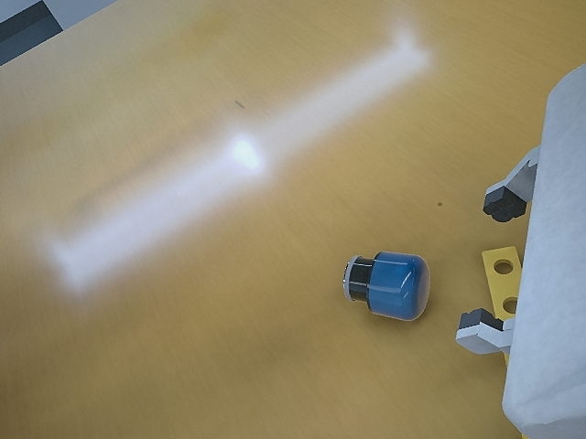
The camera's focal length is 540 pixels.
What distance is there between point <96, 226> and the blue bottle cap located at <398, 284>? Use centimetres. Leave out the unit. 32.8
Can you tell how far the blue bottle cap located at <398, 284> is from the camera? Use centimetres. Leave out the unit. 34.0
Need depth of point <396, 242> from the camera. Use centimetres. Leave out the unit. 41.2
